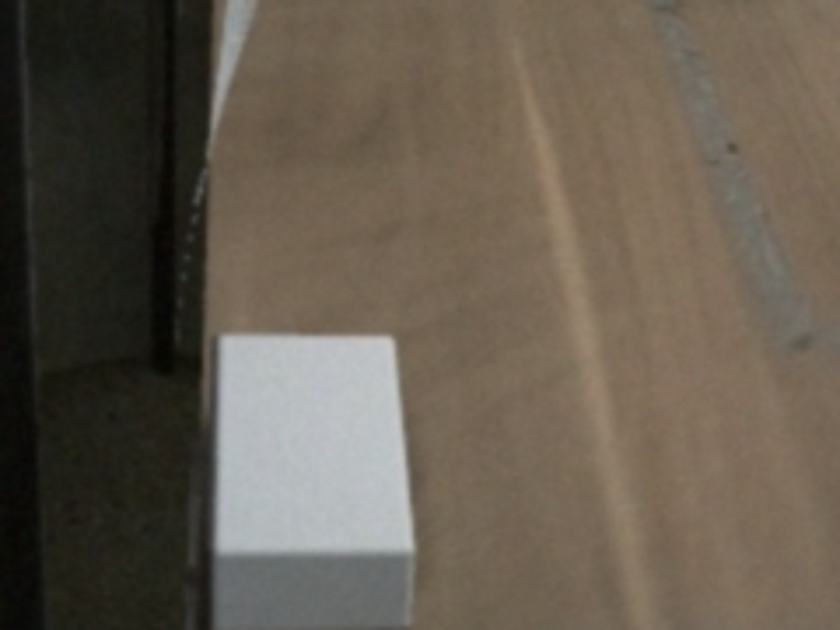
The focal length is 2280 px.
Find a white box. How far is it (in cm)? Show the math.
Location: (288, 488)
Opposite edges: (207, 486), (409, 486)
Size in the image = 409 − 207 = 202 px
Real size ≈ 7.4 cm
Distance = focal length × real size ÷ size in the image = 2280 × 7.4 ÷ 202 = 83.5 cm
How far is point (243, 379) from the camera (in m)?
0.899
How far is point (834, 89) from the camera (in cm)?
127.7
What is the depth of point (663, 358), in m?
1.024
